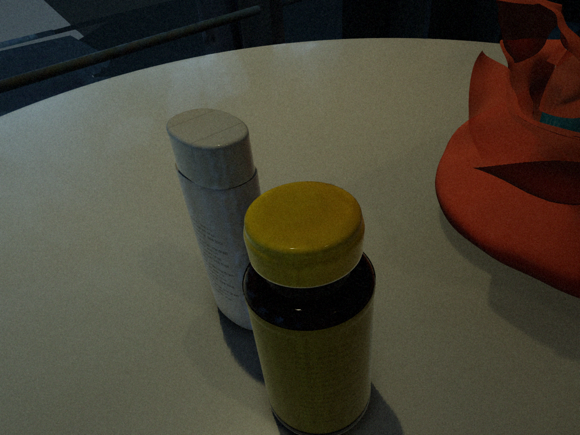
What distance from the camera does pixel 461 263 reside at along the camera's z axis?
26.5 cm

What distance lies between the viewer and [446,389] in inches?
7.90

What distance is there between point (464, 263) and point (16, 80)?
120.5 centimetres

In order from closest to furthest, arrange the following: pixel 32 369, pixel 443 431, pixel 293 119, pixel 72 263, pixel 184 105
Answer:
pixel 443 431, pixel 32 369, pixel 72 263, pixel 293 119, pixel 184 105

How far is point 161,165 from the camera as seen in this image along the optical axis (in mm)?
402

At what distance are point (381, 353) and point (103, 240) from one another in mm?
219

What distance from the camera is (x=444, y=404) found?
195mm

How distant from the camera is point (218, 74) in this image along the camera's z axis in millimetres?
600

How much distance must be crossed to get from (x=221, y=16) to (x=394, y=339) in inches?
56.24

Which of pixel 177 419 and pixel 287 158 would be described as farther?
pixel 287 158

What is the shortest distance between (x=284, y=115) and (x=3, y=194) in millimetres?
284

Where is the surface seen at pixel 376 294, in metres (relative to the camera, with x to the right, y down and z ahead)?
(0.051, 0.046, 0.251)

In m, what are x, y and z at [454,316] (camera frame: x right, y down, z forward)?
(0.091, 0.055, 0.234)

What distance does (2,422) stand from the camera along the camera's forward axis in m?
0.209

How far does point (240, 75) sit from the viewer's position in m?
0.586

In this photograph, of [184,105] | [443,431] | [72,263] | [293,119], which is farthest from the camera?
[184,105]

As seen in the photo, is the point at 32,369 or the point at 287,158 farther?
the point at 287,158

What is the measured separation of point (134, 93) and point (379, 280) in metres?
0.458

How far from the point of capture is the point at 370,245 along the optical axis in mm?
286

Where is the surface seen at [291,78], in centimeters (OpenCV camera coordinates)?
(0.2, -18.5, 56.0)

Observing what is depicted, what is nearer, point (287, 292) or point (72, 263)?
point (287, 292)

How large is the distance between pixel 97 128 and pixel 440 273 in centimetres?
41.3

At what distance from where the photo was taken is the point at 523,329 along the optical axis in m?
0.223
